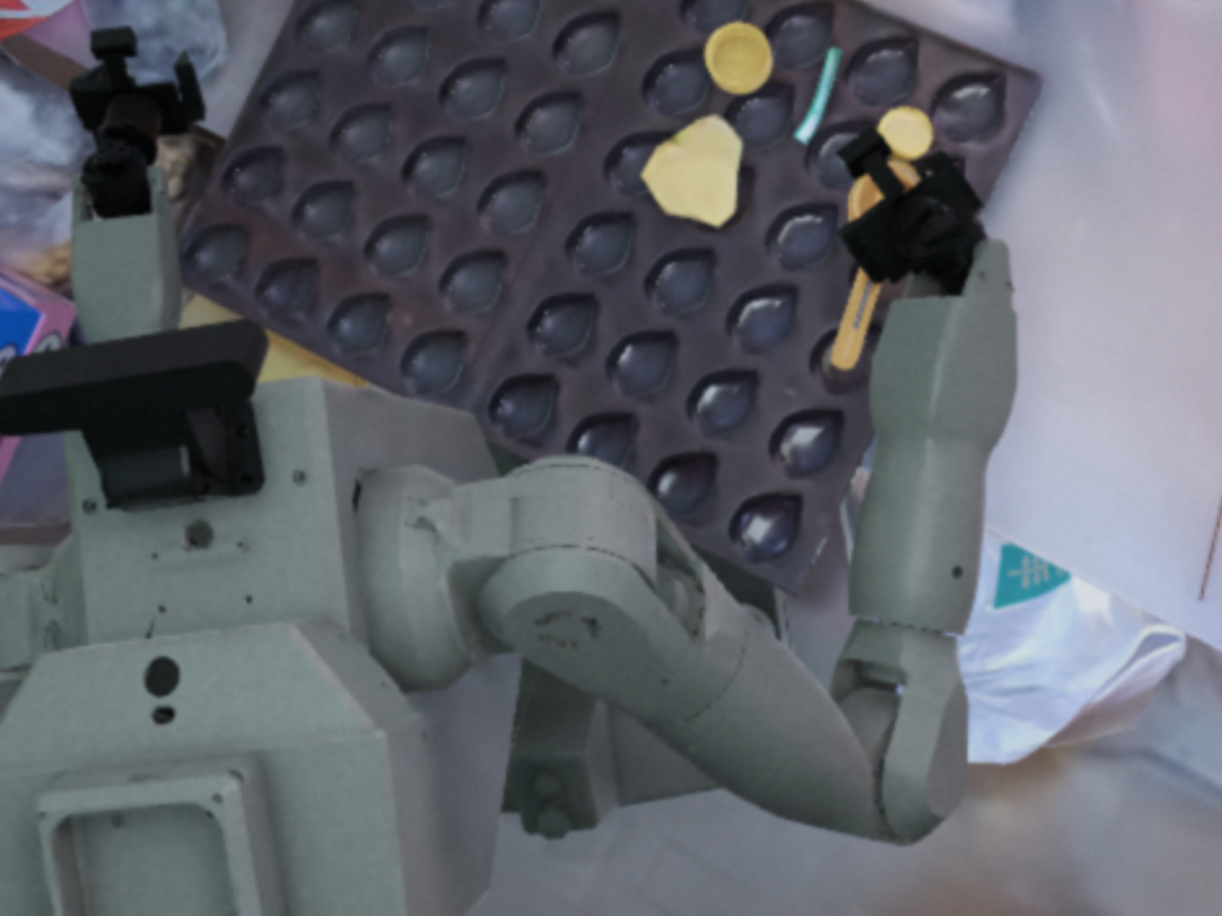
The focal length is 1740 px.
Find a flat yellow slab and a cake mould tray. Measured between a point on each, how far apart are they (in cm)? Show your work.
Flat yellow slab: at (699, 190), depth: about 186.8 cm
Cake mould tray: at (470, 63), depth: about 196.9 cm
Gap across the image: about 28.8 cm
Depth gap = 196.9 - 186.8 = 10.1 cm
Total distance = sqrt(gap across the image^2 + depth gap^2) = sqrt(28.8^2 + 10.1^2) = 30.5 cm
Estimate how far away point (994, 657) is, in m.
2.009
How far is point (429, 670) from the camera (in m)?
1.163
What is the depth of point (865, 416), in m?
1.815
